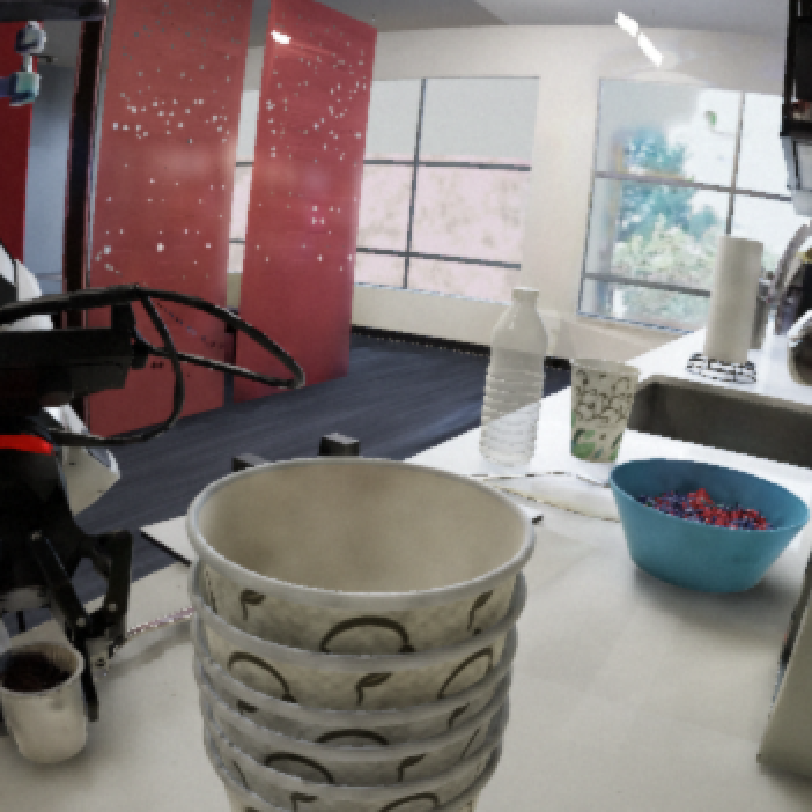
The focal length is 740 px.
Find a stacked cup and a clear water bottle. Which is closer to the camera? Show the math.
Stacked cup: pixel (429, 794), depth: about 17.2 cm
Clear water bottle: pixel (517, 401), depth: about 80.0 cm
Depths: 17.2 < 80.0
Closer: stacked cup
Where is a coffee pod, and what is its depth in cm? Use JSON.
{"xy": [56, 720], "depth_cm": 29.7}
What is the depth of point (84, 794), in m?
0.29
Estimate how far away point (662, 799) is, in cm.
33.4
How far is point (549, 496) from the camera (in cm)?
73.7
